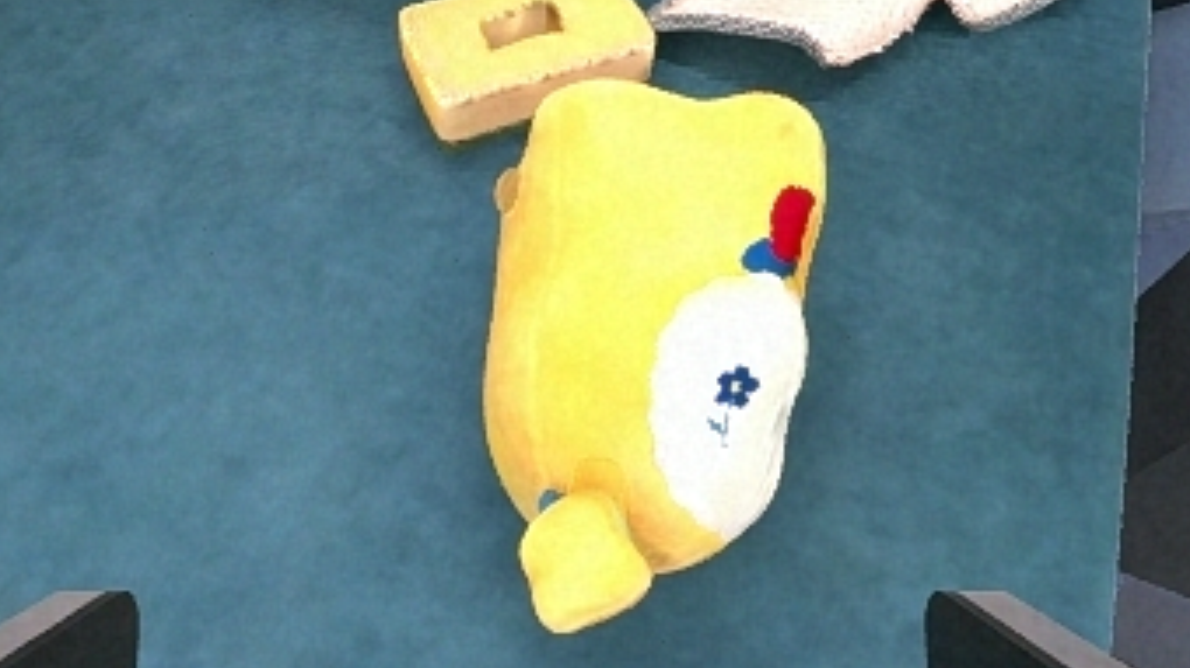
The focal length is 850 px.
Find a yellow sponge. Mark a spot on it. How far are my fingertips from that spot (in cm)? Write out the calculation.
Where the fingertips would meet: at (532, 662), depth ≈ 9.7 cm
Yellow sponge: at (551, 15), depth ≈ 41.2 cm
Ahead = object depth - fingertip depth = 41.2 - 9.7 = 31.5 cm
Right of the fingertips ≈ 0.5 cm
Down from the fingertips ≈ -15.6 cm
Distance = √(ahead² + right² + down²) = √(31.5² + 0.5² + (-15.6)²) = 35.2 cm
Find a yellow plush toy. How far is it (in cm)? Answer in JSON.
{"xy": [649, 365], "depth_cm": 23.1}
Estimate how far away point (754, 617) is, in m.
0.28
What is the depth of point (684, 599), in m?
0.28
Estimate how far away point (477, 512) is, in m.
0.30
